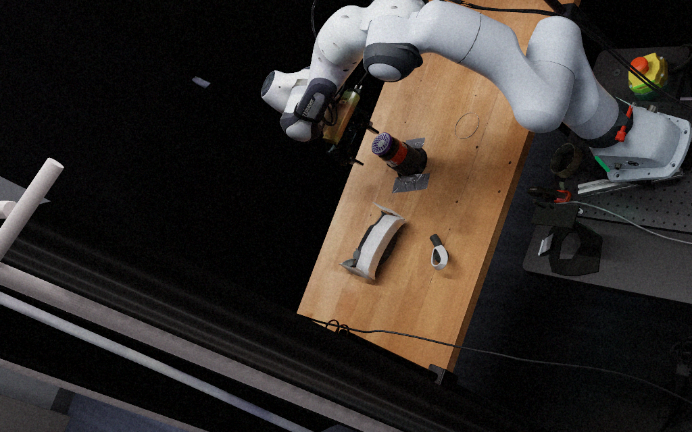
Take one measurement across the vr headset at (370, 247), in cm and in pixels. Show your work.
Real size ~ 20.0 cm
Edges: (356, 275), (391, 209)
Size in pixels = sqrt((391 - 356)**2 + (275 - 209)**2) = 75 px
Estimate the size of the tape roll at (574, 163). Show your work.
Real size ~ 8.2 cm
Edges: (557, 175), (575, 145)
Size in pixels = sqrt((575 - 557)**2 + (175 - 145)**2) = 35 px
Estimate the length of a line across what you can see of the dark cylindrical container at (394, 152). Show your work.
Real size ~ 7.0 cm
Edges: (387, 163), (402, 142)
Size in pixels = sqrt((402 - 387)**2 + (163 - 142)**2) = 26 px
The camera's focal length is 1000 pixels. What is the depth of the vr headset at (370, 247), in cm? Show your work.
Distance from the camera = focal length * real size / size in pixels = 1000 * 20.0 / 75 = 266.7 cm
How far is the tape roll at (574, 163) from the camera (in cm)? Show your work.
Distance from the camera = focal length * real size / size in pixels = 1000 * 8.2 / 35 = 234.3 cm
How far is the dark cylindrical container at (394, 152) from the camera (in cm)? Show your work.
Distance from the camera = focal length * real size / size in pixels = 1000 * 7.0 / 26 = 269.2 cm
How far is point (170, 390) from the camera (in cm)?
345.5
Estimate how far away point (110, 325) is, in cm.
157.4
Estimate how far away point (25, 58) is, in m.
2.508
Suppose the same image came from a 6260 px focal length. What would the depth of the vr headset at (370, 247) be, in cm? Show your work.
Distance from the camera = focal length * real size / size in pixels = 6260 * 20.0 / 75 = 1669.3 cm
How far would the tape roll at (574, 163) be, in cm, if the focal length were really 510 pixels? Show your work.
Distance from the camera = focal length * real size / size in pixels = 510 * 8.2 / 35 = 119.5 cm
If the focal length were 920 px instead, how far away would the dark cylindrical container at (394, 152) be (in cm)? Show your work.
Distance from the camera = focal length * real size / size in pixels = 920 * 7.0 / 26 = 247.7 cm
